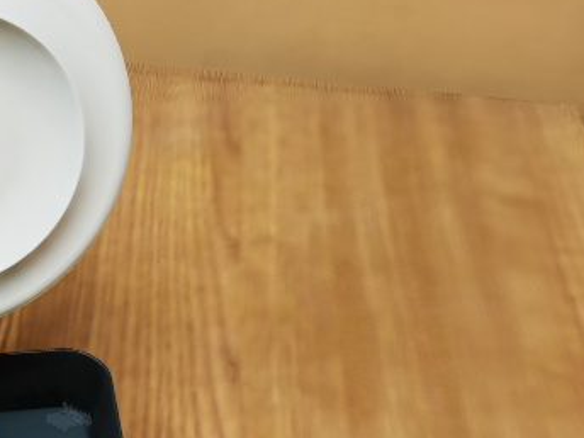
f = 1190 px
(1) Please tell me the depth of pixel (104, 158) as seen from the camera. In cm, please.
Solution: 52.5 centimetres
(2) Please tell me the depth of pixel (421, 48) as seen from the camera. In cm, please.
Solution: 89.0 centimetres
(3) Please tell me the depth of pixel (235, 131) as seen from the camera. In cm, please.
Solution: 83.5 centimetres
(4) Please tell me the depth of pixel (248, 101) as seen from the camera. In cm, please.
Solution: 86.9 centimetres
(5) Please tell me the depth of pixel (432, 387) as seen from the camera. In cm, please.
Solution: 65.5 centimetres
